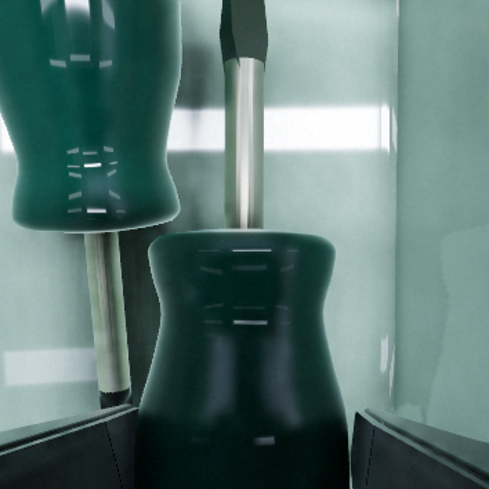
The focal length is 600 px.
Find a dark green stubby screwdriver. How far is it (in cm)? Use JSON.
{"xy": [271, 434], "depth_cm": 7.7}
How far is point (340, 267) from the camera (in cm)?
13.4
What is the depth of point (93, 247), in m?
0.109
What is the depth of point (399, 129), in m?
0.129
